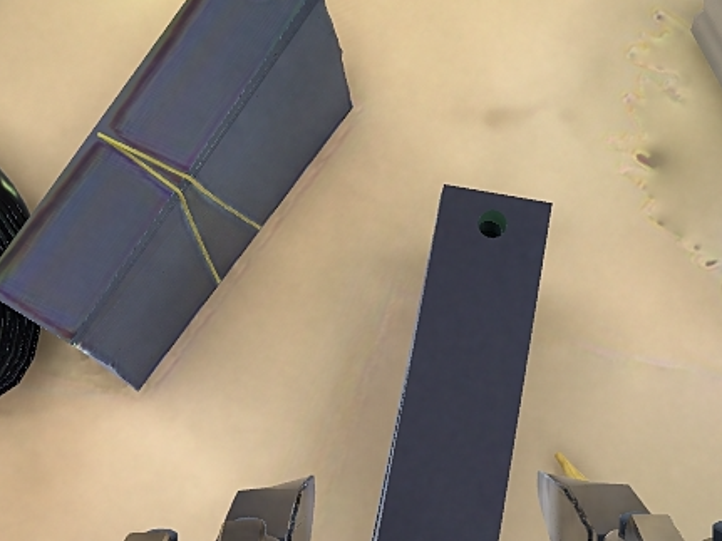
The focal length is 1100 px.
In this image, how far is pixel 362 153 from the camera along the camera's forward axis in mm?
394

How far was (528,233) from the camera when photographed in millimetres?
307

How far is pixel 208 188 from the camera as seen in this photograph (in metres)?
0.329

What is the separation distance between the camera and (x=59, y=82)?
405 millimetres

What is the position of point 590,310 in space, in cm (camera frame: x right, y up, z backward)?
(7.9, -1.4, -37.5)

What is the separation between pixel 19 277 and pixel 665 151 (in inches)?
8.88

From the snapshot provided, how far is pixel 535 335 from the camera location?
37.3 cm

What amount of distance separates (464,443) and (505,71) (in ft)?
0.539

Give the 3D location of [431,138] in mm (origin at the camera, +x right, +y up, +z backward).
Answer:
(25, 48, -395)

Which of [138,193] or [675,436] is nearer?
[138,193]

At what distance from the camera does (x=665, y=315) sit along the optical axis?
1.227 feet

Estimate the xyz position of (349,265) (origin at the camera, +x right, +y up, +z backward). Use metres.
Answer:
(-0.004, 0.002, -0.382)

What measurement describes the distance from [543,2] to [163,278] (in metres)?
0.180

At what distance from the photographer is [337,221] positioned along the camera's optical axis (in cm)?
38.7

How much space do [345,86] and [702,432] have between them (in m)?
0.169

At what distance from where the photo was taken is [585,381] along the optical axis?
36.8 cm

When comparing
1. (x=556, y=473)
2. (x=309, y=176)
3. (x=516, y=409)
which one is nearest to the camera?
(x=516, y=409)

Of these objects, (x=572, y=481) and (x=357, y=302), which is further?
(x=357, y=302)

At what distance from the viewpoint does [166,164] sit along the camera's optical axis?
1.027ft

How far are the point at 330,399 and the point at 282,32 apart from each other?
12.3 centimetres

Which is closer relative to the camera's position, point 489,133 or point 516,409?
point 516,409

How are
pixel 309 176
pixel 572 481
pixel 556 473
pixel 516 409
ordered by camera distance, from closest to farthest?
1. pixel 572 481
2. pixel 516 409
3. pixel 556 473
4. pixel 309 176

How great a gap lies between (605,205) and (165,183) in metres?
0.160
